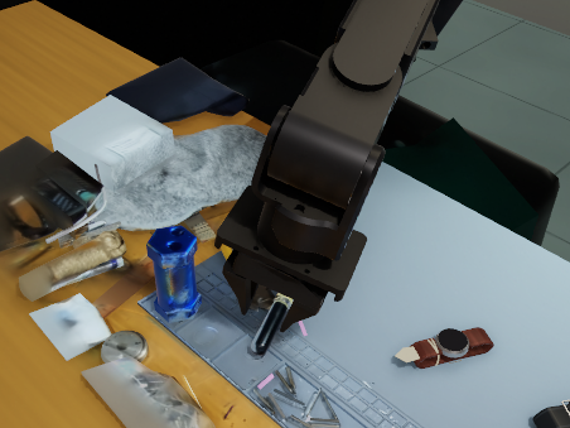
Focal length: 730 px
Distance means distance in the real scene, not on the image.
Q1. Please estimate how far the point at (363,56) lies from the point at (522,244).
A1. approximately 12.7 inches

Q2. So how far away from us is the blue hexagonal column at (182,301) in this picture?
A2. approximately 24.6 inches

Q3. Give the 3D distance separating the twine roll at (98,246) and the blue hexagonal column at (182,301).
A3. approximately 4.3 inches

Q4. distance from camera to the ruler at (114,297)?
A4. approximately 26.0 inches

